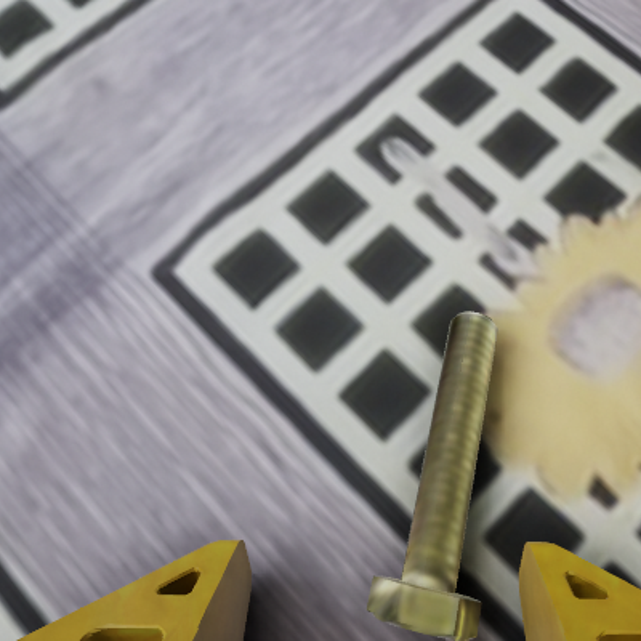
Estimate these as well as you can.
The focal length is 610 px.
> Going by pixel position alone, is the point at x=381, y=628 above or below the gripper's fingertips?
below
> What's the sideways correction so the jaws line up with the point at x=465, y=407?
1.5 cm right
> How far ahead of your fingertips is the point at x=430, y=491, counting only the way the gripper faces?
0.7 cm
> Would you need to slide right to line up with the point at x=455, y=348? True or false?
true
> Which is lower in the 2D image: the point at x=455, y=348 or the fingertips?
the fingertips
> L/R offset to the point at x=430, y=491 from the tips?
0.9 cm right
